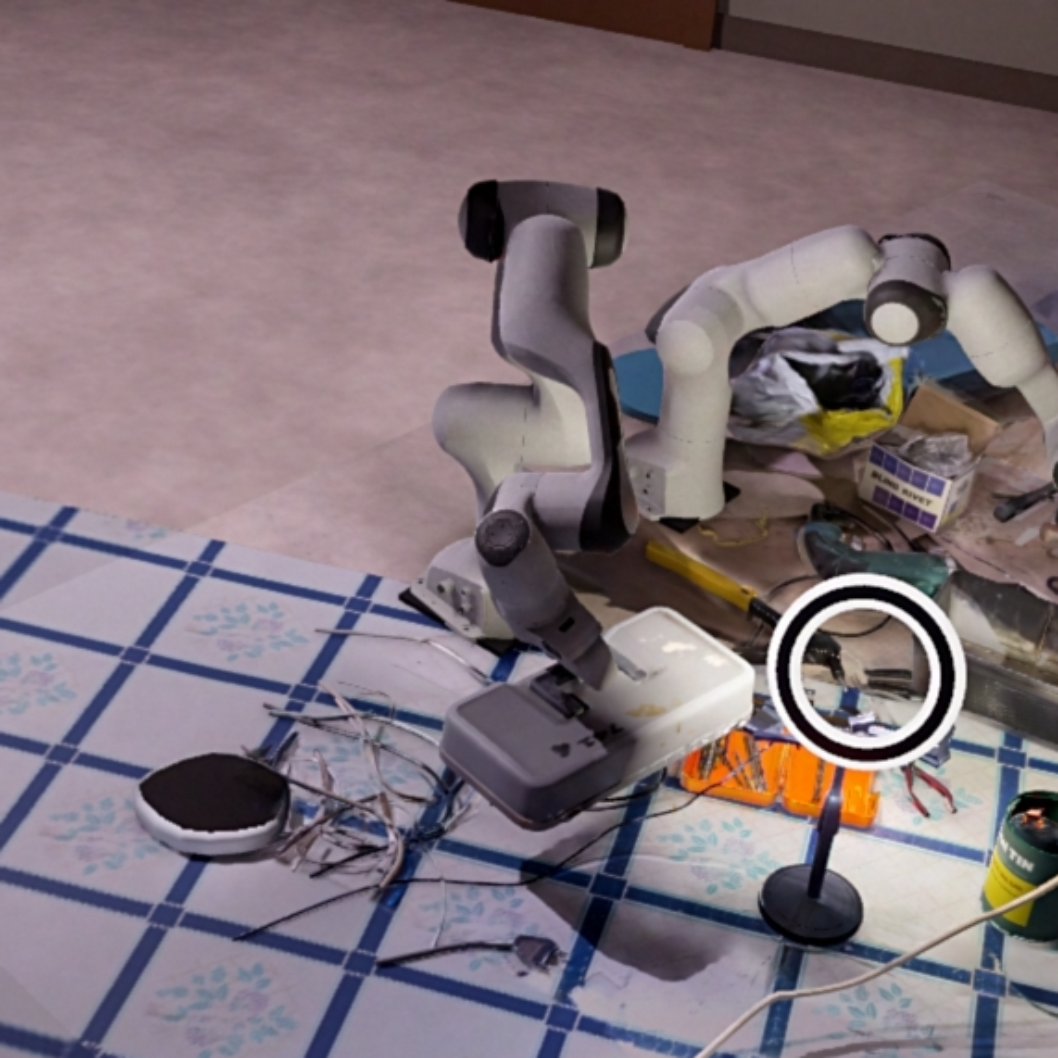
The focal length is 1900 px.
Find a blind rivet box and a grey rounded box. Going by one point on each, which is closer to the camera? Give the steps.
Blind rivet box: pixel (931, 512), depth ≈ 316.4 cm
Grey rounded box: pixel (540, 721), depth ≈ 235.5 cm
Comparison: 235.5 < 316.4
Closer: grey rounded box
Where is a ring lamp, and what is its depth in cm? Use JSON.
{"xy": [814, 903], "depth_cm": 241.0}
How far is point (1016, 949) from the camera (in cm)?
241.1
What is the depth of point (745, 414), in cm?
324.0
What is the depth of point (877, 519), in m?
3.19
